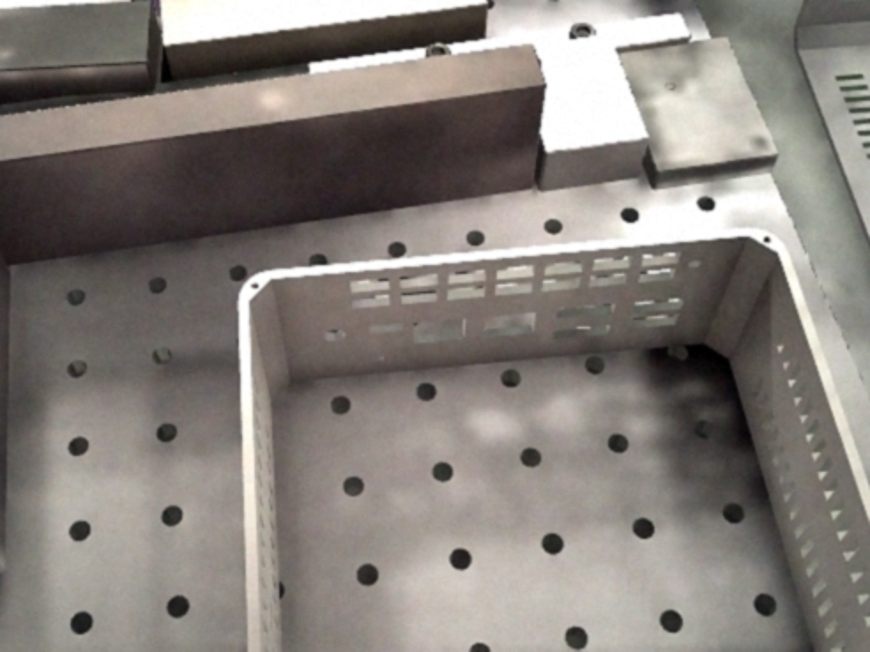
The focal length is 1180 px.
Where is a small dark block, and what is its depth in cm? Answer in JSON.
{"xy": [39, 64], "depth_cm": 38.8}
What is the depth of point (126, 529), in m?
0.321
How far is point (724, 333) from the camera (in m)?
0.338
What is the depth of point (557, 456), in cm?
33.0
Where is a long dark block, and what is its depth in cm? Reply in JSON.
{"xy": [356, 129], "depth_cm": 34.2}
